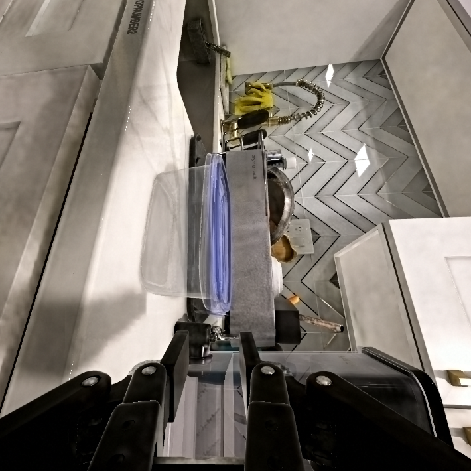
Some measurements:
Quick sanity check: is the purple lunchbox lid near (x=218, y=310) closer than 0.1 m to the end effector tips? Reply YES or NO. -> YES
Quick sanity check: is the clear lunchbox near (x=186, y=196) closer than 0.2 m to the end effector tips? Reply YES or NO. -> YES
Quick sanity check: is the point at (x=136, y=247) closer than 0.2 m to the end effector tips? Reply YES or NO. -> YES
Quick sanity check: is the point at (x=56, y=192) closer than 0.084 m to the end effector tips? Reply YES or NO. -> NO
Quick sanity check: is the point at (x=2, y=115) closer than 0.1 m to the end effector tips? Reply YES or NO. -> NO
